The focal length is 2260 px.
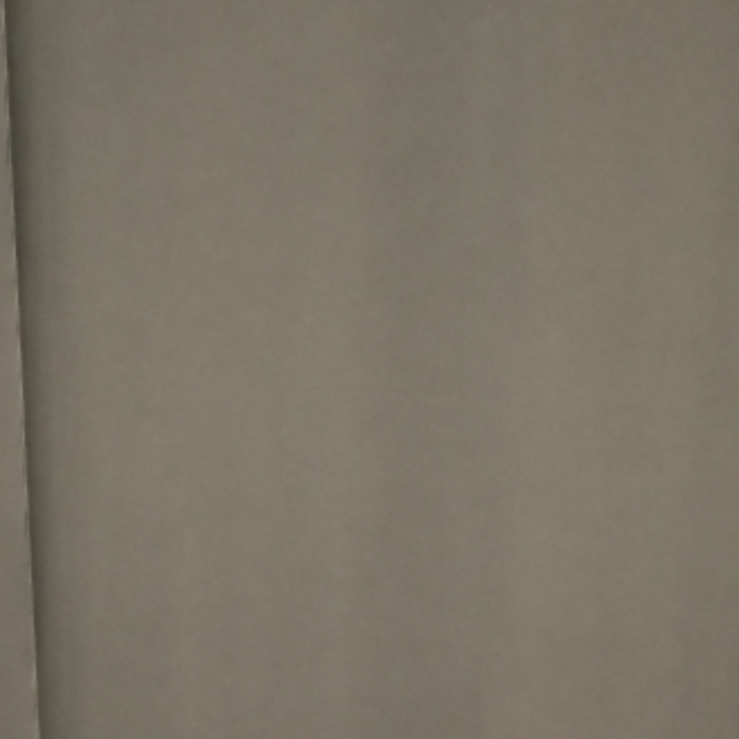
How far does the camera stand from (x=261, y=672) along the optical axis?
0.65 metres

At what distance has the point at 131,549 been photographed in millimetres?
629

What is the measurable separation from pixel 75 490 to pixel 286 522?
2.32 inches

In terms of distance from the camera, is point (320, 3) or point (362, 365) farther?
point (362, 365)

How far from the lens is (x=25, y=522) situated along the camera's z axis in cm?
61.7

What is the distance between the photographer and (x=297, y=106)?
582 mm

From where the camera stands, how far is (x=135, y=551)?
0.63 m

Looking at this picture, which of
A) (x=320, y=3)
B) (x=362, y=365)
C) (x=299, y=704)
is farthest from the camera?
(x=299, y=704)

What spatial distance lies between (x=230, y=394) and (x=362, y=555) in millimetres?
62

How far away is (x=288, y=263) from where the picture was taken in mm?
598

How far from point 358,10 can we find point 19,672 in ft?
0.69

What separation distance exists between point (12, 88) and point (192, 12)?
5.0 centimetres

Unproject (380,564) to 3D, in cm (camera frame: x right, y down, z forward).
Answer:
(0.3, 5.5, 63.6)

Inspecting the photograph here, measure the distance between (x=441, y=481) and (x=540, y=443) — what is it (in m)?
0.03

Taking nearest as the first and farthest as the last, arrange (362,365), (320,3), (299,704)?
(320,3), (362,365), (299,704)

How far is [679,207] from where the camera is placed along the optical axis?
1.964ft

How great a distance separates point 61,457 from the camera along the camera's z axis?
2.024 feet

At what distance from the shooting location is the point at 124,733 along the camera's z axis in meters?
0.65

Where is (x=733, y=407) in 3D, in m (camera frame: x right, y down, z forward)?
(0.100, 0.011, 0.623)

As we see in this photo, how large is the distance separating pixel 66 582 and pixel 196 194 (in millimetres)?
121

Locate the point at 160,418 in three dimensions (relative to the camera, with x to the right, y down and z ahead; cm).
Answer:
(-5.7, 1.3, 61.4)

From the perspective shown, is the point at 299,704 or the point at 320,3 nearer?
the point at 320,3
